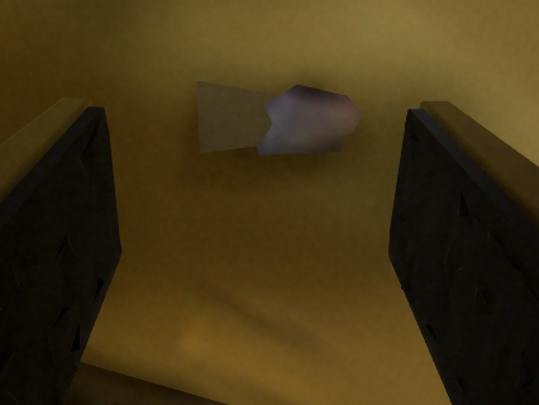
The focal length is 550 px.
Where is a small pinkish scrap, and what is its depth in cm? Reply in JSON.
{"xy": [220, 113], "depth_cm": 12.2}
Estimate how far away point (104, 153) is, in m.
0.074
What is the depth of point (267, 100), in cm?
12.5
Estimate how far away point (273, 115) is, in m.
0.123
